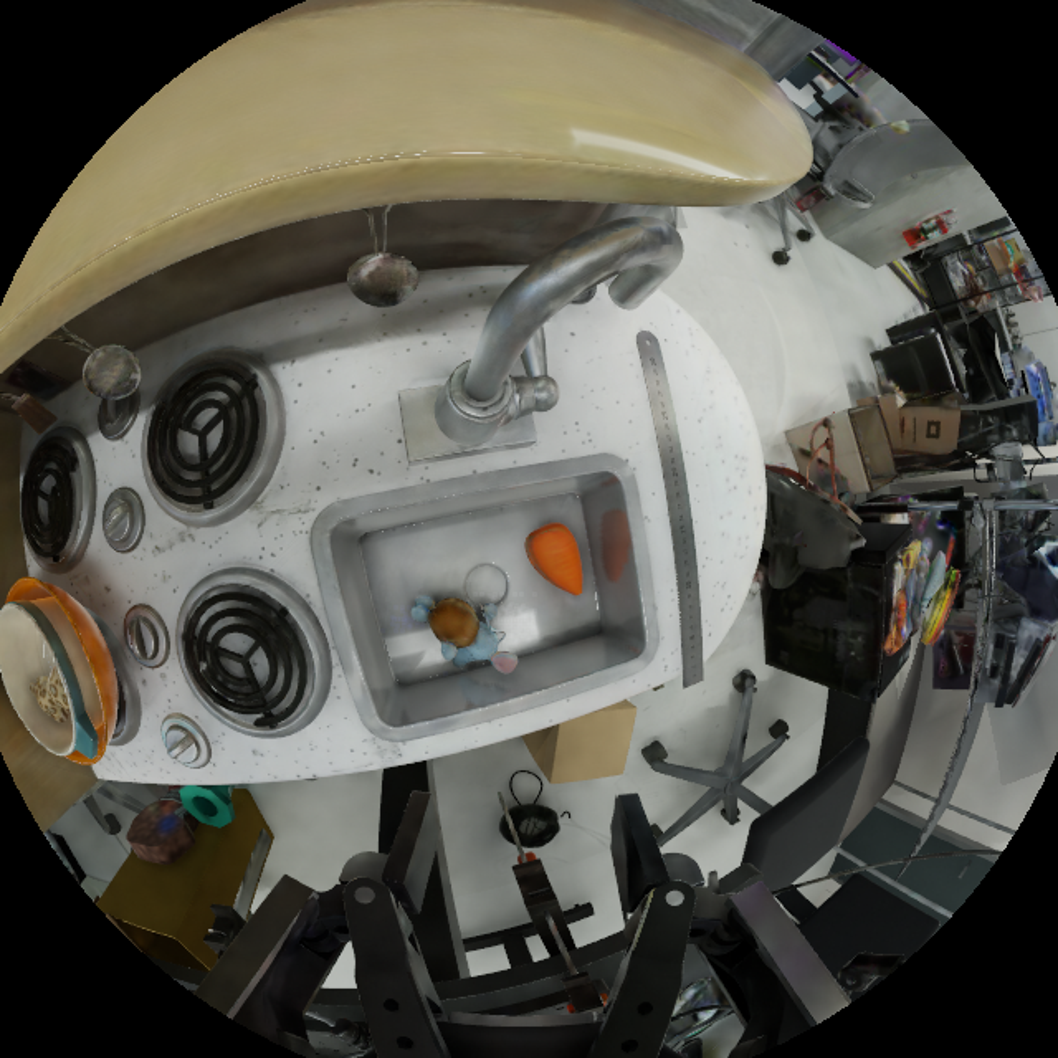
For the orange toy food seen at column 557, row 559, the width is 4 cm.
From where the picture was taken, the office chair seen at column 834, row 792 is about 60 cm away.
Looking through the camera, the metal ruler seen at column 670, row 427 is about 32 cm away.
